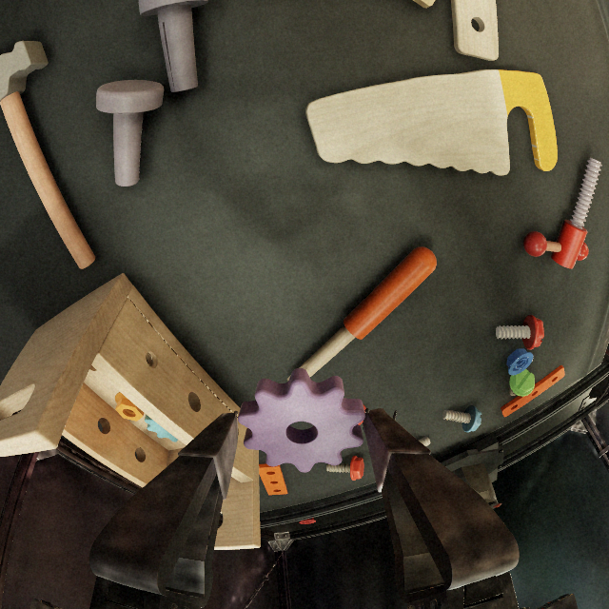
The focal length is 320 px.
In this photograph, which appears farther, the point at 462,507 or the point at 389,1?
the point at 389,1

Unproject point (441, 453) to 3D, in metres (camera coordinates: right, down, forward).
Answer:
(0.210, 0.229, 0.419)

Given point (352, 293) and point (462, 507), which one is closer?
point (462, 507)

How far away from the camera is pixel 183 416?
19.8cm

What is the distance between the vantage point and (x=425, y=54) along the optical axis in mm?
129

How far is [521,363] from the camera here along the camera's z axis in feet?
0.946

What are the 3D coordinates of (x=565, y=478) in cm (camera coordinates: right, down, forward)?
(51.9, 34.5, 40.8)

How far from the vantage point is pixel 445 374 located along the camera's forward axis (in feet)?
0.962

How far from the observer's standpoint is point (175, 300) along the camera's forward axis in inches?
8.26

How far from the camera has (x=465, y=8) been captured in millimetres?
104

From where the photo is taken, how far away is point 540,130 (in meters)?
0.147

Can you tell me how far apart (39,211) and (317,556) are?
0.786 m

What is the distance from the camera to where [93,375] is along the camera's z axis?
22.8 cm

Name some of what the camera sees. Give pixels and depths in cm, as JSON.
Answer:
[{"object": "orange handled screwdriver", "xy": [352, 322], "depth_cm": 21.7}, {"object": "toy hammer", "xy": [12, 113], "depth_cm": 10.1}, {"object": "grey nail", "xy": [127, 106], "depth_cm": 10.6}, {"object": "purple gear", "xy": [299, 448], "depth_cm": 12.7}, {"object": "red screw", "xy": [565, 245], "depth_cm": 19.2}, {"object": "pale strip", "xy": [461, 16], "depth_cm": 10.7}]

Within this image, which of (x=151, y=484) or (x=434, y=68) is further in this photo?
(x=434, y=68)

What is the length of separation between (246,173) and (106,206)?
0.301 ft

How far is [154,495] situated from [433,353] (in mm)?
256

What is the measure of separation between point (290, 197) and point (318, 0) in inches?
4.59
